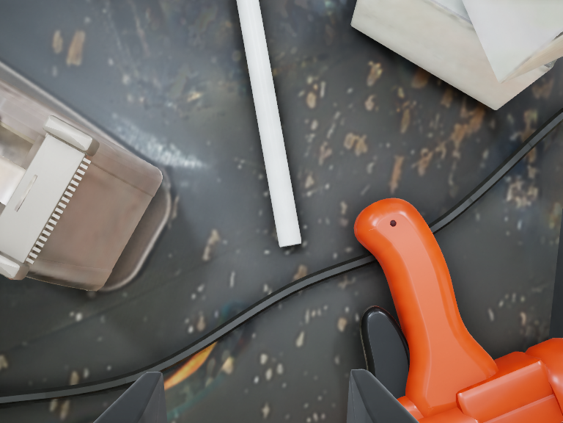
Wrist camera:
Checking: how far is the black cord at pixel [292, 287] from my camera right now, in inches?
I'd say 12 in.
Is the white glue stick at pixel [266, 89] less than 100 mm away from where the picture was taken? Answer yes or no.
no
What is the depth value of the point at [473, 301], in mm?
Estimated at 304 mm.
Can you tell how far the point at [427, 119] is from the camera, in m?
Estimated at 0.31 m.
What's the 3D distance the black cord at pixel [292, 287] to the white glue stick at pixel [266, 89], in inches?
4 in
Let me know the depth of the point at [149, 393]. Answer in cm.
The camera is 10 cm from the point at [149, 393].
